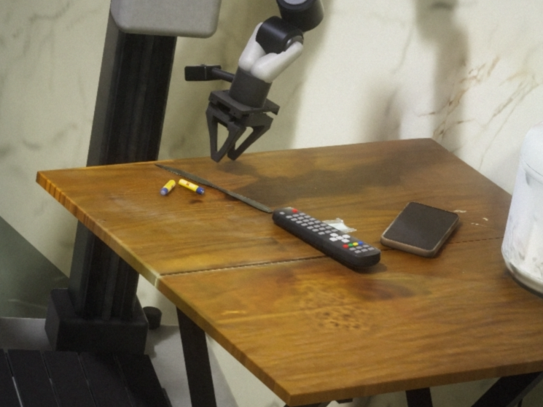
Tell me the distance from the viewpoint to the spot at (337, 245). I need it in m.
4.3m
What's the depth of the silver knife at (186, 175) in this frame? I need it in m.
4.5m
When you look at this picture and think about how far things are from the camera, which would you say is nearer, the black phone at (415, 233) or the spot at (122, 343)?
The black phone at (415, 233)
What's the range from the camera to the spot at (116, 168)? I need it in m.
4.5m
